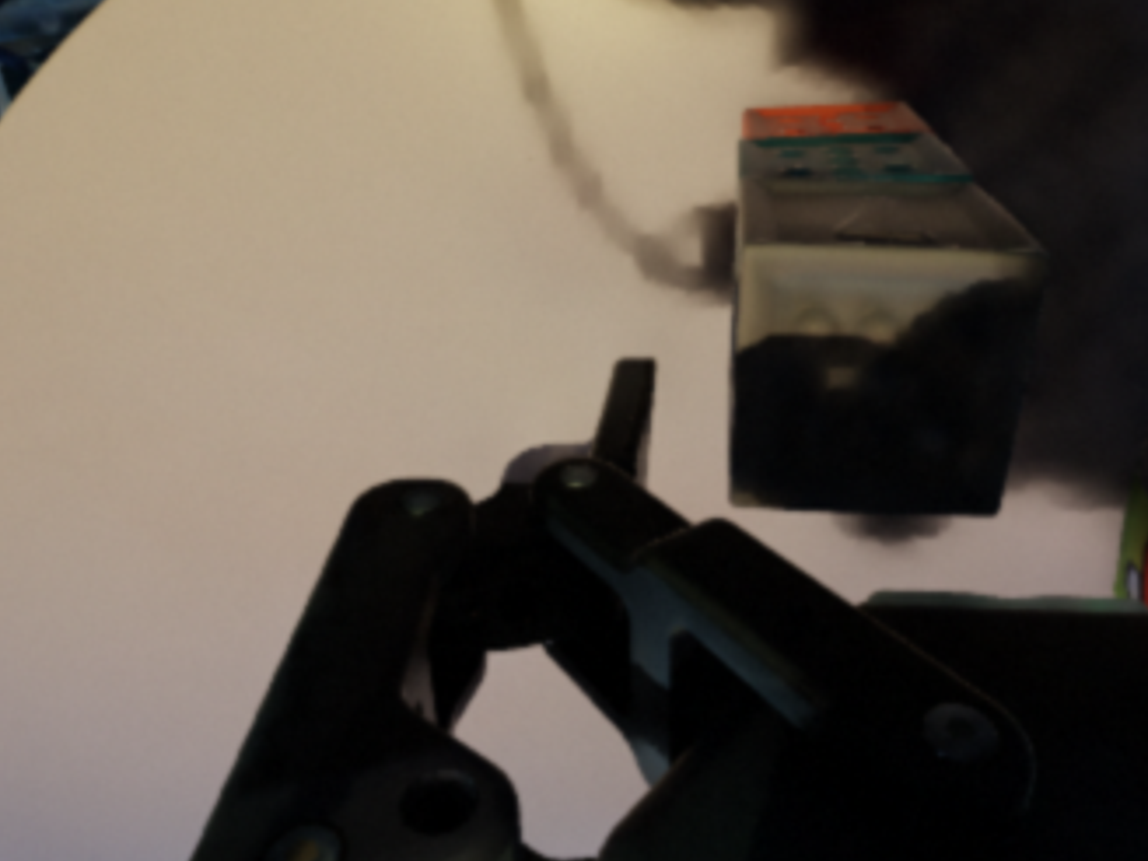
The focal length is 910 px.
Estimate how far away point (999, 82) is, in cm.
30.0
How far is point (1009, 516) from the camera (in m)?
0.372
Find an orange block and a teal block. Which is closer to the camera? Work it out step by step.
Orange block: at (887, 120), depth ≈ 28.4 cm
Teal block: at (757, 162), depth ≈ 23.0 cm
Comparison: 23.0 < 28.4
Closer to the camera: teal block
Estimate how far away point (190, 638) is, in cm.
41.8
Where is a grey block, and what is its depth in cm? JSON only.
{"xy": [876, 407], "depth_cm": 17.3}
